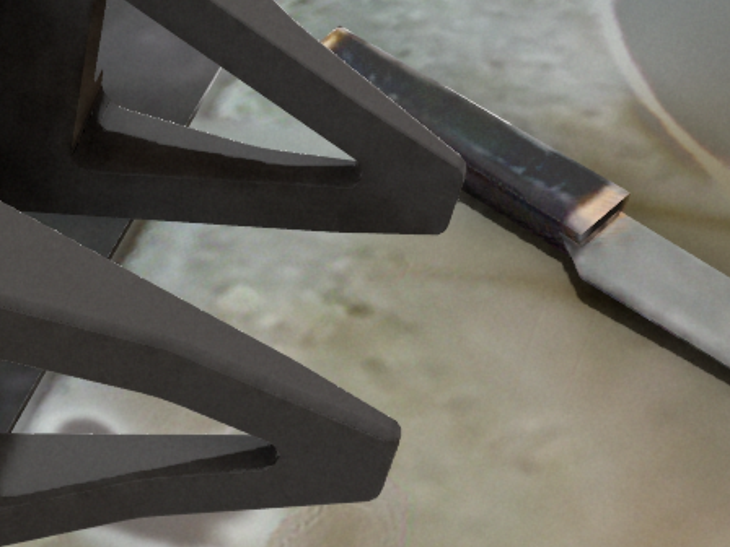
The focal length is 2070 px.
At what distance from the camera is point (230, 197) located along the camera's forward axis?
1.050ft

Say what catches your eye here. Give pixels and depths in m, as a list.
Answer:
- palette knife (714, 315): 0.555 m

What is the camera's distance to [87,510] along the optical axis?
27.9cm

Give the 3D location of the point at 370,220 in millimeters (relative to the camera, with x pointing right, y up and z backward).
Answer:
(1, 8, -316)

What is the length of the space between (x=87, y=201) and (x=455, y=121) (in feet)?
0.92

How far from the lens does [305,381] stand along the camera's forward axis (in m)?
0.27

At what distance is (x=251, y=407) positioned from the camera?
0.26 meters

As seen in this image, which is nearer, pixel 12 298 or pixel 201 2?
pixel 12 298

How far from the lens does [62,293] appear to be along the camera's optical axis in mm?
250

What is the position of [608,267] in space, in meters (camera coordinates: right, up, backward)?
(0.067, 0.002, -0.566)

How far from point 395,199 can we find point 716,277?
0.880ft

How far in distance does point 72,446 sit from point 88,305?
0.119 feet

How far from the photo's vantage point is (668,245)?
1.876ft

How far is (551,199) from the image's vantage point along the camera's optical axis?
57.6 centimetres

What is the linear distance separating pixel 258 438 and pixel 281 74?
0.183ft

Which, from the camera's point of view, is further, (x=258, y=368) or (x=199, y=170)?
(x=199, y=170)

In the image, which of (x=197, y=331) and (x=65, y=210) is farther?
(x=65, y=210)

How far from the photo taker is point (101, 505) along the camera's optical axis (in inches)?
10.98
